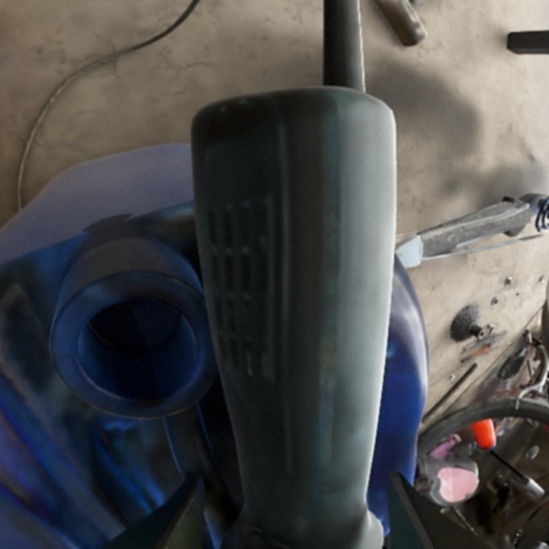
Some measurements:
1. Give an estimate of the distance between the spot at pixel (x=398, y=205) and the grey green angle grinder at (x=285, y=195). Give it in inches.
Just about 25.8 in.
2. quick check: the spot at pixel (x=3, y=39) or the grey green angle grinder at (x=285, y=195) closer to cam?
The grey green angle grinder at (x=285, y=195) is closer.
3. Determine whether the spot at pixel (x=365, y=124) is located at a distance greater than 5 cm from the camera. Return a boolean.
true
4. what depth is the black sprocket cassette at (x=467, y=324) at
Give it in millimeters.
861 mm.
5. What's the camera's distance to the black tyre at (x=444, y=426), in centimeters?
About 97.8 cm from the camera.
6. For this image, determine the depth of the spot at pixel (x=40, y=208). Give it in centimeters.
22.3 cm.
